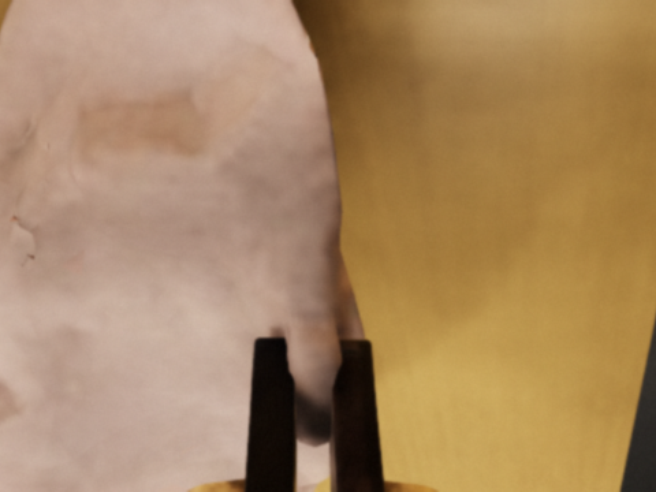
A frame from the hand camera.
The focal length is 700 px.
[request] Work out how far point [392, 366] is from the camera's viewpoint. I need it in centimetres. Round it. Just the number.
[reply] 23
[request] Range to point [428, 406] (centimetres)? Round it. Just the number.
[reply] 25
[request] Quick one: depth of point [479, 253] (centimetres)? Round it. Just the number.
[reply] 19
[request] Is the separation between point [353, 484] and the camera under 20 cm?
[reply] yes
